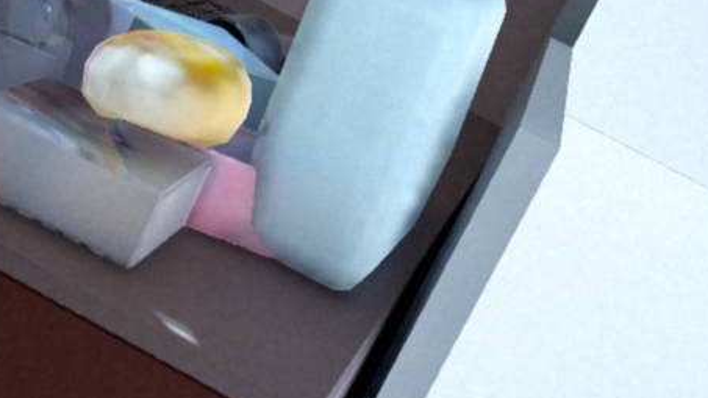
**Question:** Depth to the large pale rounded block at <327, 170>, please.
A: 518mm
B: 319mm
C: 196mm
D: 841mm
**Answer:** D

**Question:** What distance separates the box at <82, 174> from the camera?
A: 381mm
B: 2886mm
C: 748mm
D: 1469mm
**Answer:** C

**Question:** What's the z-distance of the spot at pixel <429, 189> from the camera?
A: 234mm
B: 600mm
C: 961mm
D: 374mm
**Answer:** C

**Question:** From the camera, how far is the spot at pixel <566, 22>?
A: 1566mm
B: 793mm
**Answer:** A

